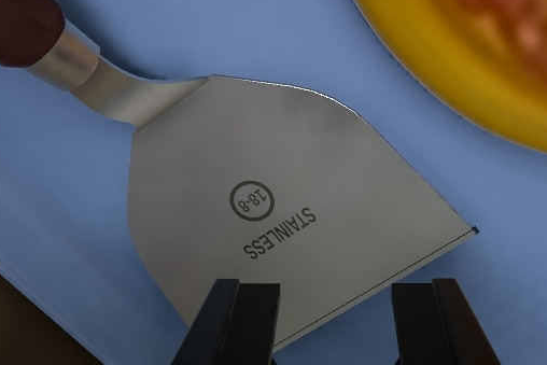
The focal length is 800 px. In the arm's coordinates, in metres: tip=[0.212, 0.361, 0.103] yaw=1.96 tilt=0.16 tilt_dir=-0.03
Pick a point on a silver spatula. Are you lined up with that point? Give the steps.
Silver spatula: pixel (341, 190)
Where the gripper would land: (354, 167)
Offset right in the image ~ -0.003 m
Offset up in the image ~ -0.007 m
Image right, in the arm's axes = (cos(yaw), sin(yaw)) = (cos(1.96), sin(1.96)) = (-0.379, 0.925)
Image up, in the arm's axes = (-sin(yaw), cos(yaw)) = (-0.925, -0.379)
Move = offset right * image right + offset up * image up = -0.003 * (-0.379, 0.925) + (-0.007) * (-0.925, -0.379) = (0.008, 0.000) m
Goal = tip + move = (0.212, 0.361) + (0.008, 0.000) = (0.220, 0.361) m
Length of the move = sqrt(0.008**2 + 0.000**2) = 0.008 m
Lined up (within 0.02 m)? 0.008 < 0.02, so yes
